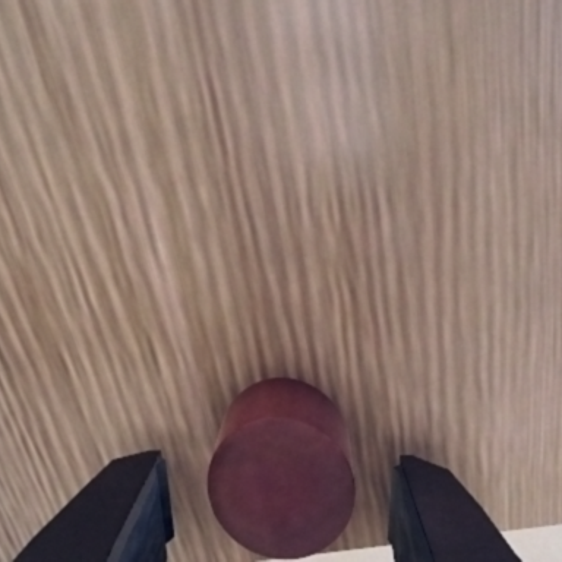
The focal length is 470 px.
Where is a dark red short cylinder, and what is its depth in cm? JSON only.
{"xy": [293, 458], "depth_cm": 10.3}
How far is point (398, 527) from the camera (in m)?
0.10
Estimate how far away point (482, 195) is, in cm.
10.1
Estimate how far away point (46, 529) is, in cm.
8.1
